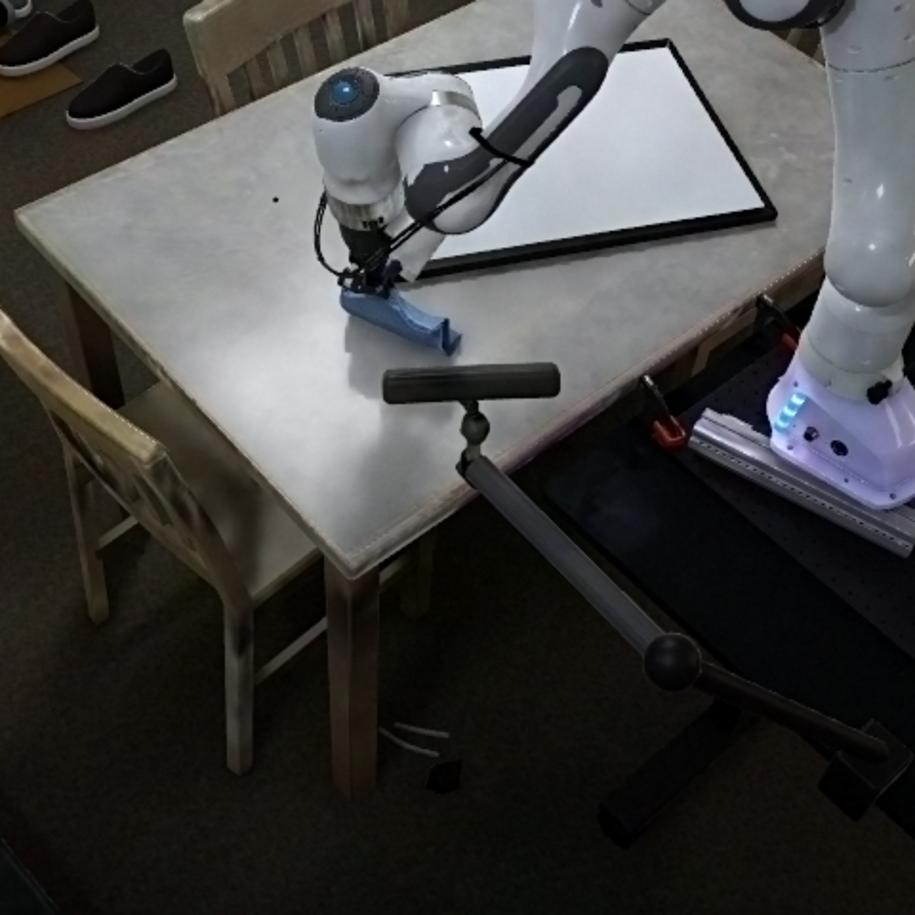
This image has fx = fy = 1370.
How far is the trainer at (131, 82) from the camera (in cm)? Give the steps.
Physical size ≈ 28.3 cm
Edges: (66, 118), (171, 61)
Apparent size = √((171 - 66)² + (118 - 61)²) = 119 px
Distance = focal length · physical size / apparent size = 1370 · 28.3 / 119 = 325.8 cm
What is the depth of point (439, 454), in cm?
169.7
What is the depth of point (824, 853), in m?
2.208
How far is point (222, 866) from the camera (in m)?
2.129
